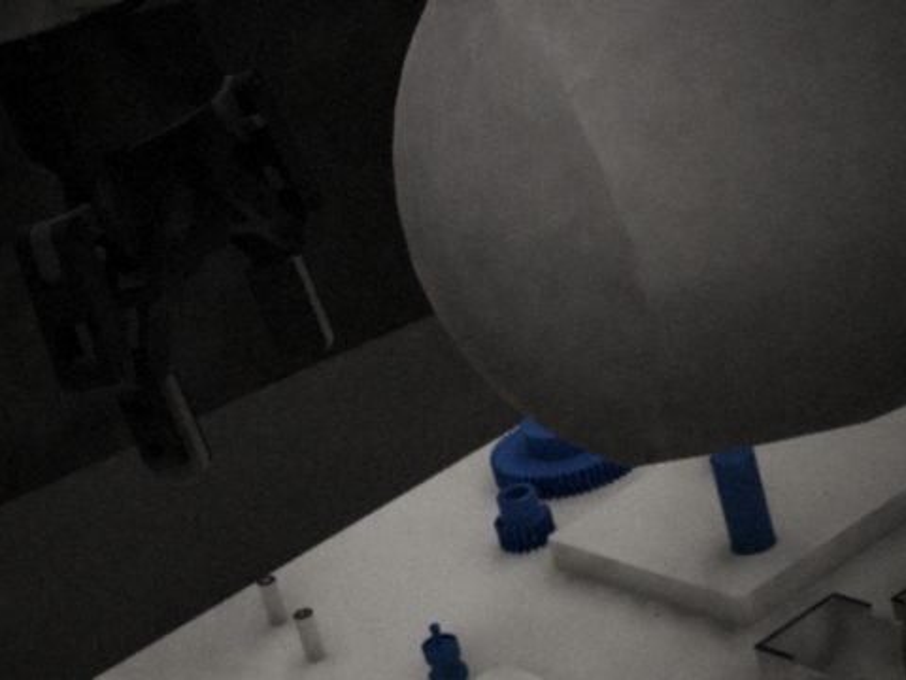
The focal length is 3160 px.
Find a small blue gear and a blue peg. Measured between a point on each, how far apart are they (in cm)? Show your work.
Small blue gear: pixel (516, 529), depth ~ 119.9 cm
Blue peg: pixel (737, 480), depth ~ 110.9 cm
Offset in the image plane ~ 7.5 cm
Depth offset = 119.9 - 110.9 = 9.0 cm
Straight-line distance = sqrt(offset in the image plane**2 + depth offset**2) = sqrt(7.5**2 + 9.0**2) = 11.7 cm
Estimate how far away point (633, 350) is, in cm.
52.7
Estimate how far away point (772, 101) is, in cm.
51.7
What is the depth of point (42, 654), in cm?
125.1
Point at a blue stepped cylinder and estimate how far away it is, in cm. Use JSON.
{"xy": [444, 645], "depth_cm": 112.1}
